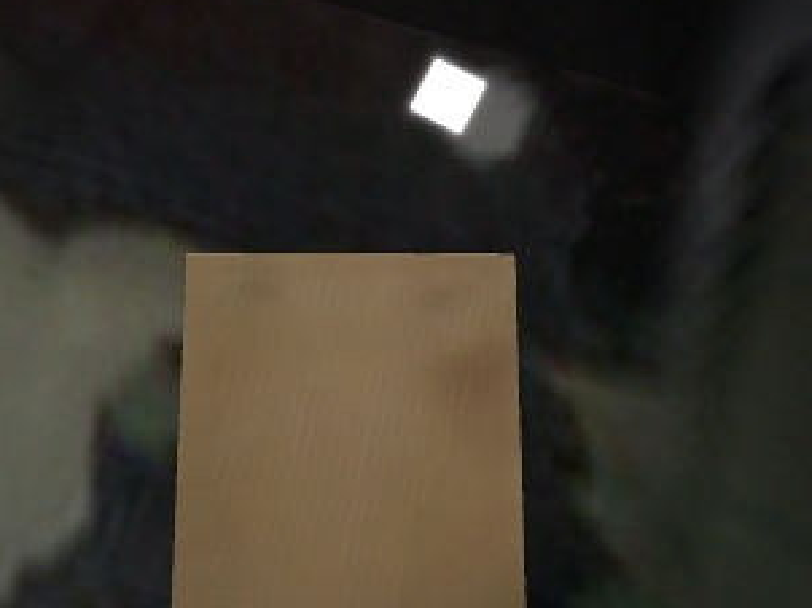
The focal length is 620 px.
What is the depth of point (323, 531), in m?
0.108
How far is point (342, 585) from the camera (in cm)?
10.7
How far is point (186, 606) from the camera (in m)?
0.107
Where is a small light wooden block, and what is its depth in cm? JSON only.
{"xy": [332, 485], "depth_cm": 10.9}
